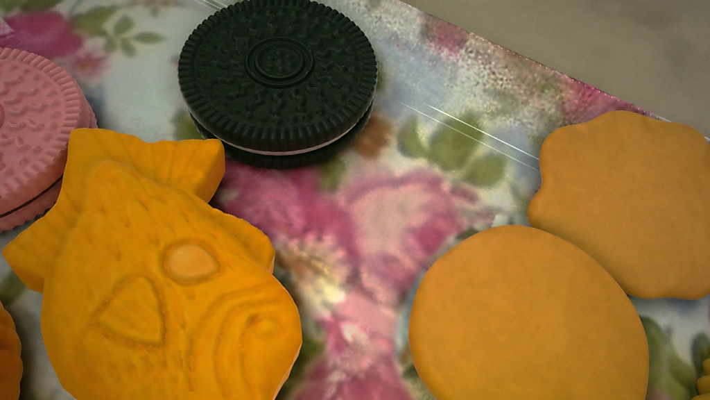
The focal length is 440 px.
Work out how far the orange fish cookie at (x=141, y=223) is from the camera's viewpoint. 2.7 inches
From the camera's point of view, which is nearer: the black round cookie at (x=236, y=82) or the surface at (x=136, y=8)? the black round cookie at (x=236, y=82)
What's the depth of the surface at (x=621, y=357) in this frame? 3.0 inches
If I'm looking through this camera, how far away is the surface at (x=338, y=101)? 3.9 inches
